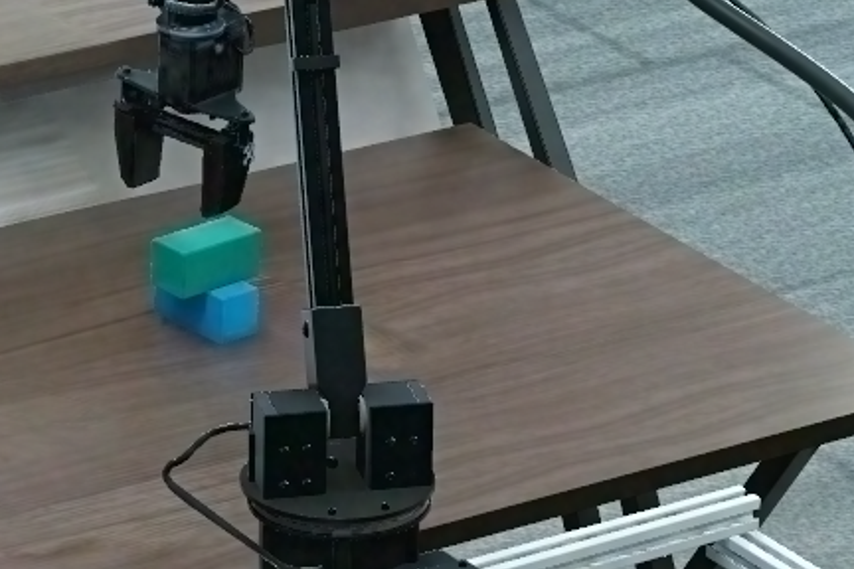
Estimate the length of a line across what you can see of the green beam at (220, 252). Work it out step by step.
Real size ≈ 6.7 cm
Endpoints: (150, 274), (260, 240)
Size in the image = √((260 − 150)² + (274 − 240)²) = 115 px
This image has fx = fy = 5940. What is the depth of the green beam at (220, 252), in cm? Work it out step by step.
Depth = focal length × real size / size in the image = 5940 × 6.7 / 115 = 346.1 cm
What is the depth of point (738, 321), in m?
3.504
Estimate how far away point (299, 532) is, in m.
3.049
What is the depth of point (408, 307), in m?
3.499
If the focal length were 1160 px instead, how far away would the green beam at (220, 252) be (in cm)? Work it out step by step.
Depth = focal length × real size / size in the image = 1160 × 6.7 / 115 = 67.6 cm
